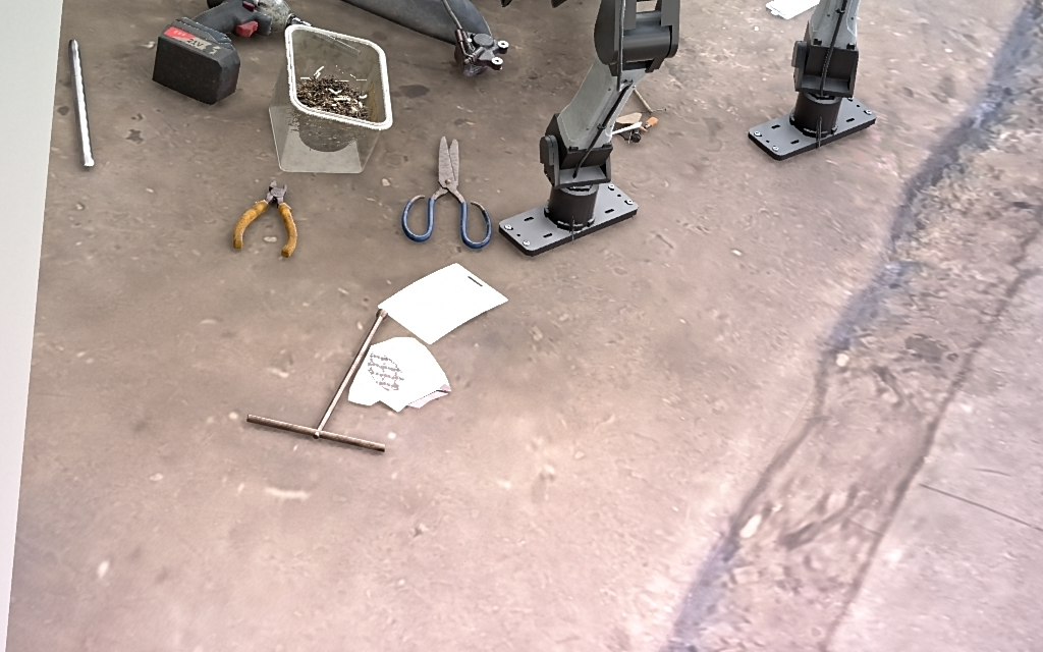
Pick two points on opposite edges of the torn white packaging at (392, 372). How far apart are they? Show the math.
Physical span ~ 11.1 cm
Edges: (361, 366), (447, 383)
Span in pixels = sqrt((447 - 361)**2 + (383 - 366)**2) = 88 px
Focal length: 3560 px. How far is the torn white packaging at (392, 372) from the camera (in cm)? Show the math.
Depth = focal length * physical span / span in pixels = 3560 * 11.1 / 88 = 449.0 cm
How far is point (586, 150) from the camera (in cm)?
469.4
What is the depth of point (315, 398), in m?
4.44
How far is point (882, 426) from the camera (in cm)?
461.2
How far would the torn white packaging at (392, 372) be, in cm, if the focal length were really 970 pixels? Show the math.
Depth = focal length * physical span / span in pixels = 970 * 11.1 / 88 = 122.4 cm
